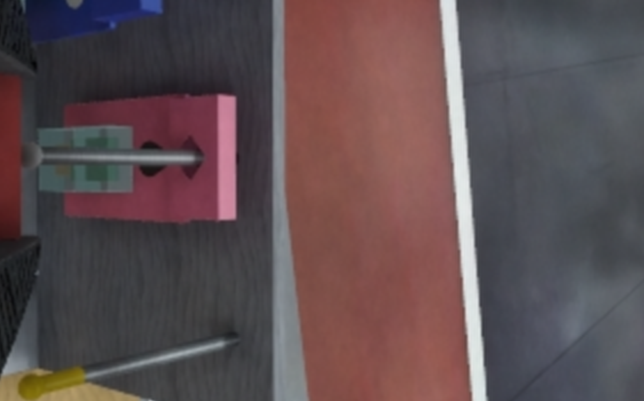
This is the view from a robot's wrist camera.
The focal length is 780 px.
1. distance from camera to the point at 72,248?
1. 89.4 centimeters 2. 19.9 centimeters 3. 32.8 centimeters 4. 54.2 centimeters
3
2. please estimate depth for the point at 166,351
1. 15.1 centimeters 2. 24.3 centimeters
2
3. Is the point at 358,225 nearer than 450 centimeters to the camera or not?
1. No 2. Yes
2
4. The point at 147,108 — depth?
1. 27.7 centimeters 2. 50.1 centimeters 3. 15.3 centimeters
1
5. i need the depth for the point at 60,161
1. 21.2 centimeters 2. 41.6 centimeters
1
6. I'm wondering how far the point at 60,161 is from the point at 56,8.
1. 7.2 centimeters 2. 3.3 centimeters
1
